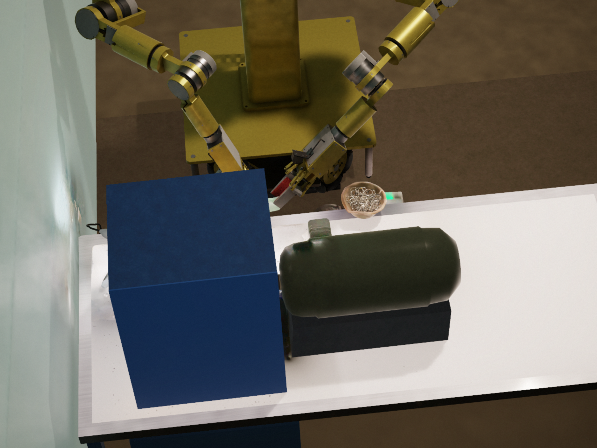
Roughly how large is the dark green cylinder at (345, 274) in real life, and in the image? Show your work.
Physical size ~ 38.7 cm
Endpoints: (280, 281), (460, 262)
Size in pixels = sqrt((460 - 280)**2 + (281 - 262)**2) = 181 px
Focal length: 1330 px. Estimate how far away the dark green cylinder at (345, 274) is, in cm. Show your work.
Depth = focal length * physical size / size in pixels = 1330 * 38.7 / 181 = 284.4 cm
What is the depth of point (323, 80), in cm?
363.7
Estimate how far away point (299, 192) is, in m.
3.07
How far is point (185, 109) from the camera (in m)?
2.94
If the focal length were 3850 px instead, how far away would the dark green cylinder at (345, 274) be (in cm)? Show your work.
Depth = focal length * physical size / size in pixels = 3850 * 38.7 / 181 = 823.2 cm
